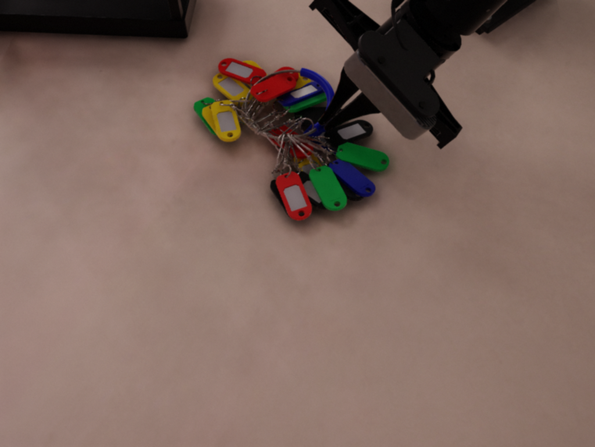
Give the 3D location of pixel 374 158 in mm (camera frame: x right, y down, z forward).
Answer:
(69, -58, 819)

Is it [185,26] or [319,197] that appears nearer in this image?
[319,197]

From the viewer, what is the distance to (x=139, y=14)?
0.94m

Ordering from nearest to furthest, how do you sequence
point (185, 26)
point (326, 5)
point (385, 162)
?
1. point (326, 5)
2. point (385, 162)
3. point (185, 26)

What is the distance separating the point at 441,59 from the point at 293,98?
172 millimetres

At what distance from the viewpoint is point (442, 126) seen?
76.5cm

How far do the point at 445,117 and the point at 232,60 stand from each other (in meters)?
0.23

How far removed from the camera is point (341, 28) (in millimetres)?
753

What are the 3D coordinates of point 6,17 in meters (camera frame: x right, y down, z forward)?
(-0.293, -0.207, 0.922)

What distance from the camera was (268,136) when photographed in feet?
2.71

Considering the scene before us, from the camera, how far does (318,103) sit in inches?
33.65

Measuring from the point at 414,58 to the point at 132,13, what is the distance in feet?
1.22

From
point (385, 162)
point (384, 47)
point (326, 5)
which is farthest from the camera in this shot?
point (385, 162)

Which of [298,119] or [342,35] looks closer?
[342,35]

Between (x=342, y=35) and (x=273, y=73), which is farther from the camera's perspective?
(x=273, y=73)

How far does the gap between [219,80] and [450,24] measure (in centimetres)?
25.5

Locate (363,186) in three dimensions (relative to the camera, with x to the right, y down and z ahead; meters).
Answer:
(0.057, -0.032, 0.796)

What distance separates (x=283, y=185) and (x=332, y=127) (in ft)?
0.23

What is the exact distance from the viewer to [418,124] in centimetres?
68.4

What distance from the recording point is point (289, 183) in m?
0.79

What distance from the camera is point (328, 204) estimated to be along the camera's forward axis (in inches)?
30.73

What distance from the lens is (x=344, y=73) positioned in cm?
76.2

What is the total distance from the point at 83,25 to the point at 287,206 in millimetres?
309
